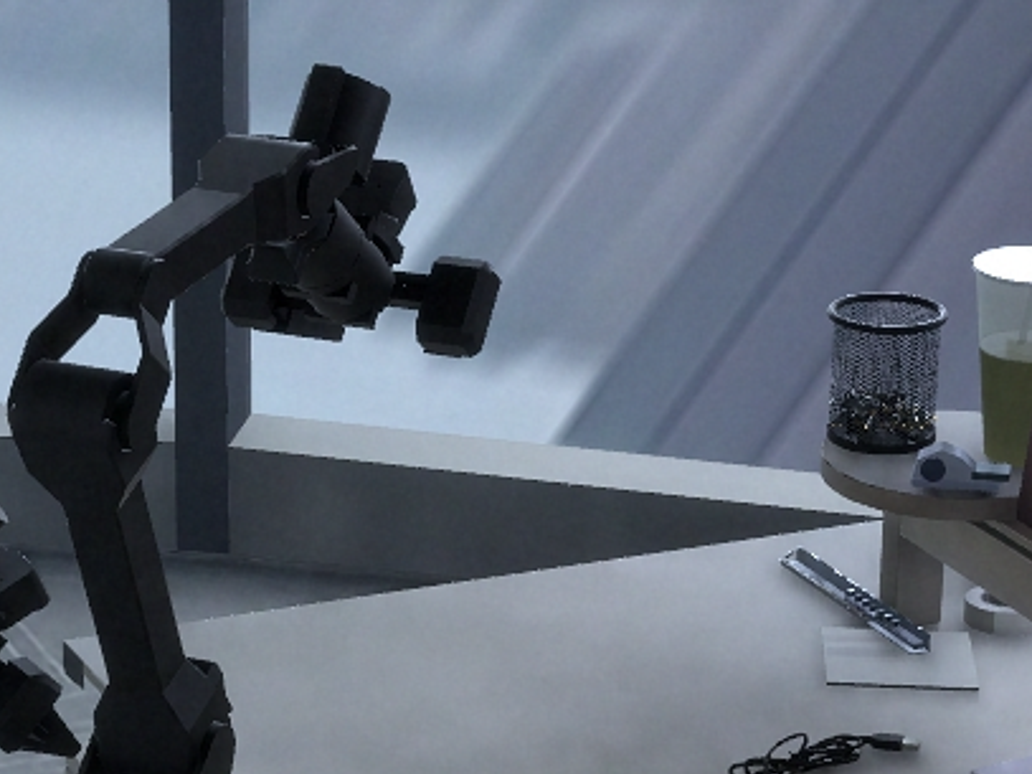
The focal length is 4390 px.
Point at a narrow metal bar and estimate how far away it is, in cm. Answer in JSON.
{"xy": [858, 597], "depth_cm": 329.5}
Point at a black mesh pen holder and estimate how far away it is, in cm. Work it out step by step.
Position in the image: (893, 427)
Opposite edges: (834, 373), (938, 373)
Apparent size = 938 − 834 = 104 px
True size ≈ 7.4 cm
Depth = focal length × true size / apparent size = 4390 × 7.4 / 104 = 312.4 cm
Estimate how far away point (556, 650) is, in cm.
323.5
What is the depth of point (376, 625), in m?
3.285
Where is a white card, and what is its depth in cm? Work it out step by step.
Position in the image: (850, 653)
Opposite edges: (824, 656), (973, 662)
Apparent size = √((973 − 824)² + (662 − 656)²) = 149 px
True size ≈ 10.8 cm
Depth = focal length × true size / apparent size = 4390 × 10.8 / 149 = 318.2 cm
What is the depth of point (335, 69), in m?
2.812
